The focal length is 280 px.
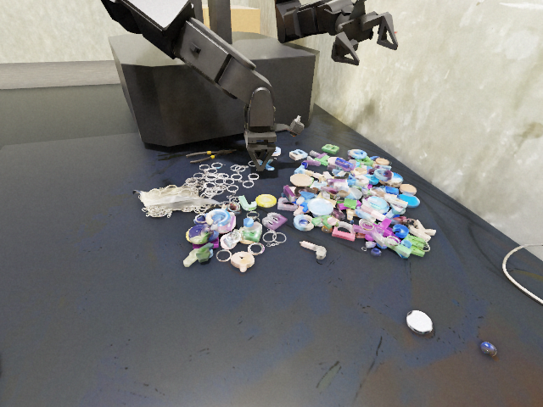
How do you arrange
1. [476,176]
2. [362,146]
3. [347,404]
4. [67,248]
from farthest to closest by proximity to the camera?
[362,146] > [476,176] > [67,248] > [347,404]

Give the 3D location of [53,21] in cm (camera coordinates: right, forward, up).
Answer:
(-126.3, 159.9, 105.6)

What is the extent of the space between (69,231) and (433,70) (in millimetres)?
889

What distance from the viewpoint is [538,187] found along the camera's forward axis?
51.7 centimetres

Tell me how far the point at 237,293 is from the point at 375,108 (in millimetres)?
739

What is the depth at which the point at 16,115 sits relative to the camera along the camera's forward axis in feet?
3.286

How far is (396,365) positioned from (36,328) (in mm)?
502

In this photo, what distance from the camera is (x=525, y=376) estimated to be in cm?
36.1

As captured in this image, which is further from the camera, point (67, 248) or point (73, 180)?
point (73, 180)

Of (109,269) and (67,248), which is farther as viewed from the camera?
(67,248)

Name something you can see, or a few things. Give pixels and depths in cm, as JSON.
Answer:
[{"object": "chunky charm", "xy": [254, 235], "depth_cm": 52.9}]

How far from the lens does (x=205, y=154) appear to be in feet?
2.673

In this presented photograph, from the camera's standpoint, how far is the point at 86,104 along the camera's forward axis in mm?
1117

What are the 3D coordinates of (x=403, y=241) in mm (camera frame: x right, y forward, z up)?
(255, 533, -73)

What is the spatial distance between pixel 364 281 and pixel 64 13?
7.047ft

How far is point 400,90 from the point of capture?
0.778 meters

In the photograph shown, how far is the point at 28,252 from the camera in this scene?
49.9 cm

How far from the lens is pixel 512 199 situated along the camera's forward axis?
562mm
